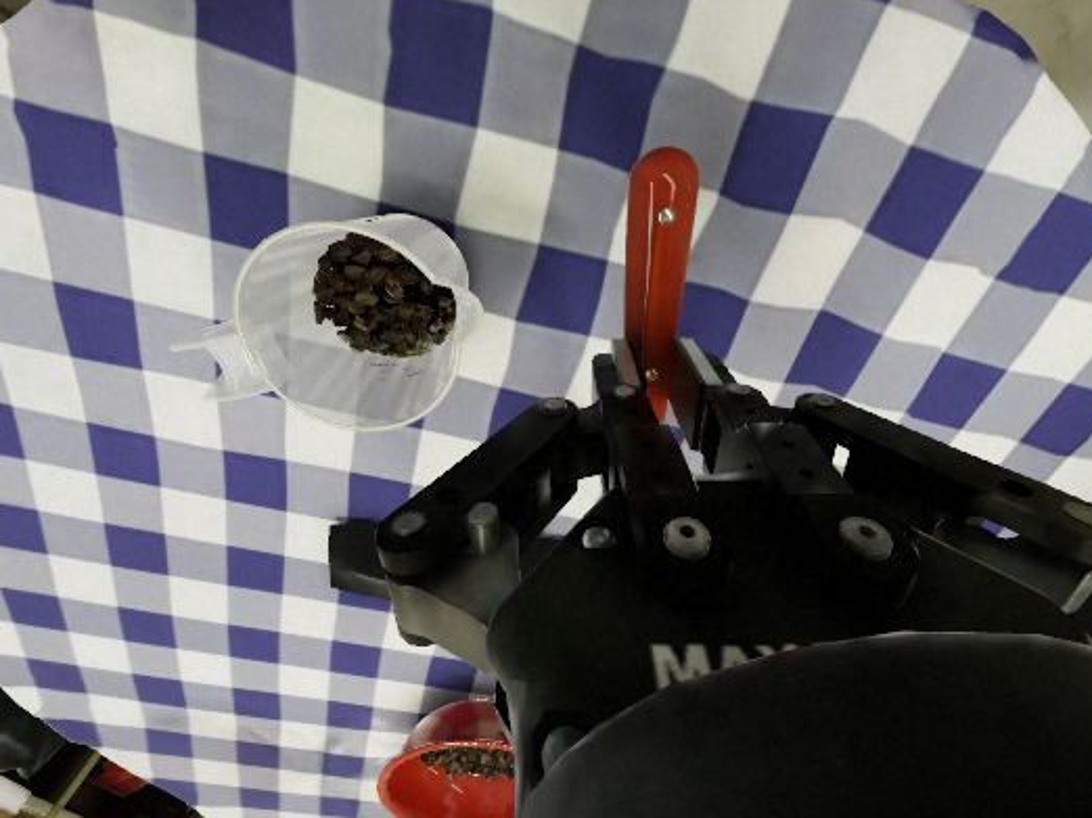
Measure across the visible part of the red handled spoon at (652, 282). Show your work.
Actual size ≈ 1.8 cm
Endpoints: (623, 279), (683, 287)
Size in the image = sqrt((683 - 623)^2 + (287 - 279)^2) = 61 px
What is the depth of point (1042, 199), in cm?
24.4
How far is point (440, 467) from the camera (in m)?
0.321
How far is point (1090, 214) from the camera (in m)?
0.246
